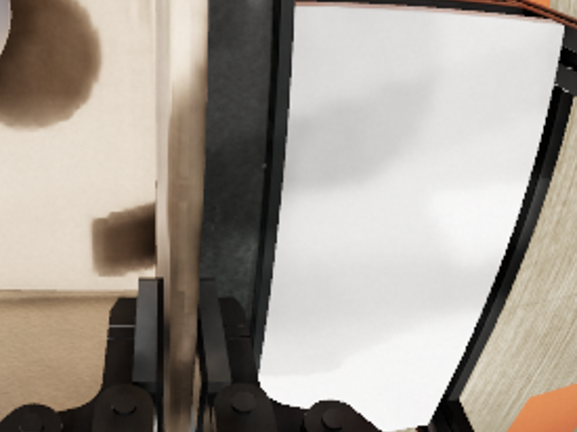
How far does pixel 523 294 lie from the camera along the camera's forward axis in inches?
56.82

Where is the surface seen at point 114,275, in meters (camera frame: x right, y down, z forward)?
(-0.070, 0.025, 0.207)

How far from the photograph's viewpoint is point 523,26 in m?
0.22

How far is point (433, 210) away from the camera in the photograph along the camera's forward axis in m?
0.27

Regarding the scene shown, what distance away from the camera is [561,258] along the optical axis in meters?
1.41

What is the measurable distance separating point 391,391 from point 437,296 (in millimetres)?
84

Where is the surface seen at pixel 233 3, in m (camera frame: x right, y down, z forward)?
(-0.018, -0.078, 0.185)

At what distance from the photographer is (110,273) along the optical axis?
0.675ft

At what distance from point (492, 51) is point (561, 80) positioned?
4.6cm

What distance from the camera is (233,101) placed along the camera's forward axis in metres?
0.21

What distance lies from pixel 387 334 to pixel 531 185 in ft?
0.41

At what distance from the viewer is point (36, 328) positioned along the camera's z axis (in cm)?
18.7

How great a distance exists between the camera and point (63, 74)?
0.16 m

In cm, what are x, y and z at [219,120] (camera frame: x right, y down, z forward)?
(-2.7, -3.8, 20.9)

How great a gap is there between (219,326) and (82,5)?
0.11m

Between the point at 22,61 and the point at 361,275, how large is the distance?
198mm

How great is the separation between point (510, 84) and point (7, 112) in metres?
0.22

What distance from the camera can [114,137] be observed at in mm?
176
